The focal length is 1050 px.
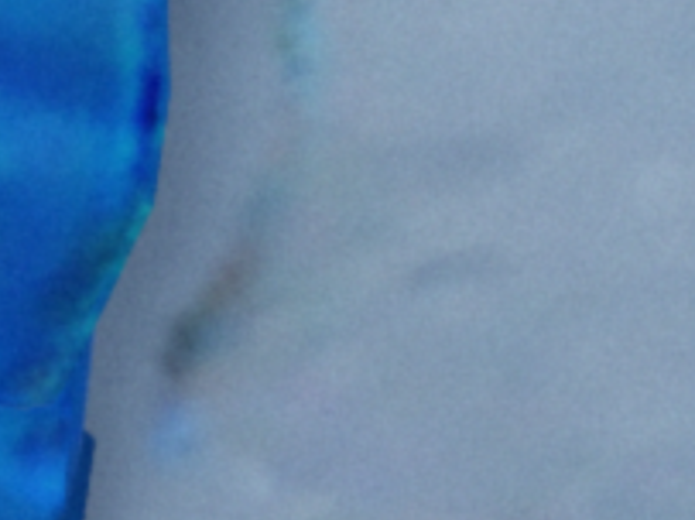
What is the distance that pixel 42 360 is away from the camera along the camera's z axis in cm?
17.8

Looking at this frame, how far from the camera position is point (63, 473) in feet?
0.645

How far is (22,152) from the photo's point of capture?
172 millimetres

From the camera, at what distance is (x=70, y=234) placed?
0.576 ft

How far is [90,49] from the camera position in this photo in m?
0.174

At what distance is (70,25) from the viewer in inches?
6.81

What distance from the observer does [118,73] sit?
176 millimetres

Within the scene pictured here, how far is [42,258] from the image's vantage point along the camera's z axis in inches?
6.88

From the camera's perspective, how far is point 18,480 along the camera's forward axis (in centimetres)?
19.5
